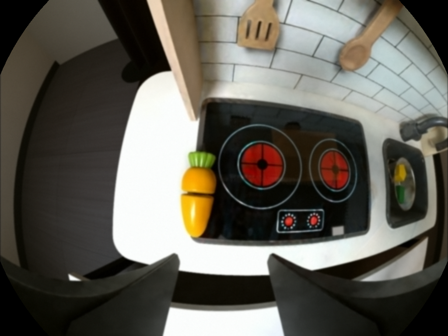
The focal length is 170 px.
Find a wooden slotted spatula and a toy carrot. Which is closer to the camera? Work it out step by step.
Wooden slotted spatula: pixel (266, 14), depth ≈ 9.9 cm
Toy carrot: pixel (204, 178), depth ≈ 16.2 cm
Compare the depths: 9.9 < 16.2
Closer to the camera: wooden slotted spatula
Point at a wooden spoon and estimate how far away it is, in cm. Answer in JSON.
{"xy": [355, 52], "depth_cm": 11.3}
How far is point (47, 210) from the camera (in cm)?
70.4
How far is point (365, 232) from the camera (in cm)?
18.4
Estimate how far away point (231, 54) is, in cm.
17.7
